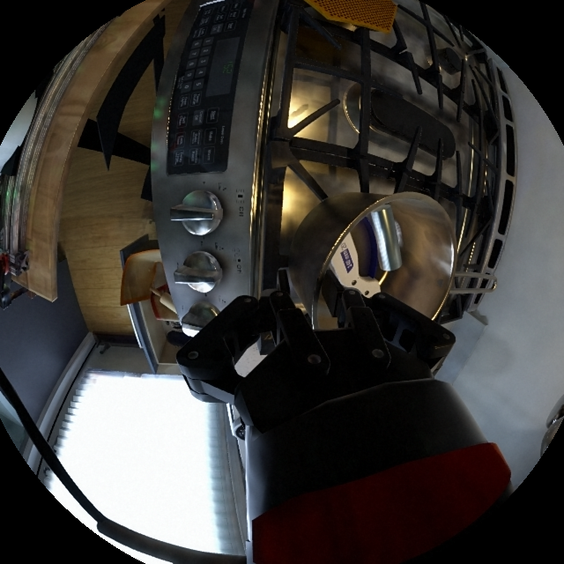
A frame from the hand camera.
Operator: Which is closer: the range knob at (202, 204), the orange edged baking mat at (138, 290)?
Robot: the range knob
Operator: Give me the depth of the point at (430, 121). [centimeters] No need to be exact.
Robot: 24 centimeters
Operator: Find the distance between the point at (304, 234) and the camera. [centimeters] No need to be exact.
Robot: 20 centimeters
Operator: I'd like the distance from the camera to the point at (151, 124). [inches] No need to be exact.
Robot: 30 inches
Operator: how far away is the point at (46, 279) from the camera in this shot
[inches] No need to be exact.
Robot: 8 inches
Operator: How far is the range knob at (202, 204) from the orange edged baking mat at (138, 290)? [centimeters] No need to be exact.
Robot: 83 centimeters
